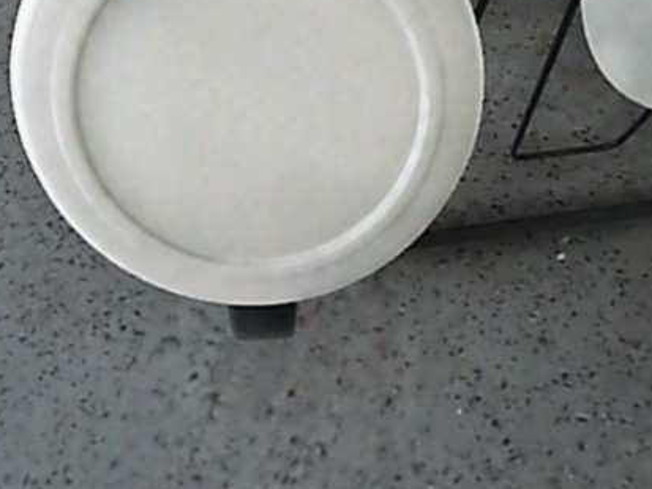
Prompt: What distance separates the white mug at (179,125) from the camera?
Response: 0.138 m

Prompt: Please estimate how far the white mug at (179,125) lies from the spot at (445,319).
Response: 0.158 m

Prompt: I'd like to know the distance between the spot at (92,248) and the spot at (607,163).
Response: 0.197 m

